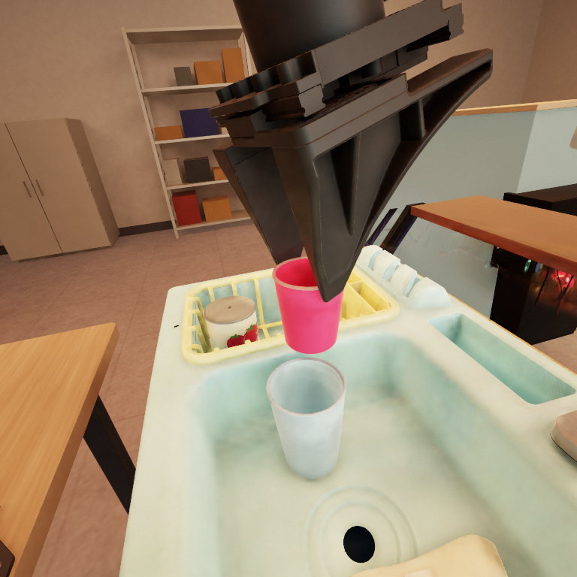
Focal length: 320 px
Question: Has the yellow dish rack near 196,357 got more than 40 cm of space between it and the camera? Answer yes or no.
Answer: No.

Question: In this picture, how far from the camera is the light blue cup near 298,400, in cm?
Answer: 22.9

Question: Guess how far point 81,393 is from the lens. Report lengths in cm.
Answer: 37.3

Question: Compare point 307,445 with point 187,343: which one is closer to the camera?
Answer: point 307,445

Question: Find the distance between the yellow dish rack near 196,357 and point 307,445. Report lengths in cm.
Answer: 10.1

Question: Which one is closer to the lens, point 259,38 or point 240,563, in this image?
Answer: point 259,38

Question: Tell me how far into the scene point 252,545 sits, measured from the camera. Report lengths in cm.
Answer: 18.1

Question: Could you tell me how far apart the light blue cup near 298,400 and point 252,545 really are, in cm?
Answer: 8.6

